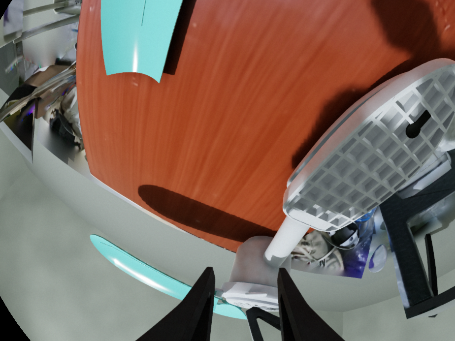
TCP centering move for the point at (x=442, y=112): 0.116 meters right and 0.096 meters up.
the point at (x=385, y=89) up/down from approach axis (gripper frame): 0.102 meters up.
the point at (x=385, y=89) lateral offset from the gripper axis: 0.077 meters right.
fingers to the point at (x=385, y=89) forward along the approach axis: 0.028 meters.
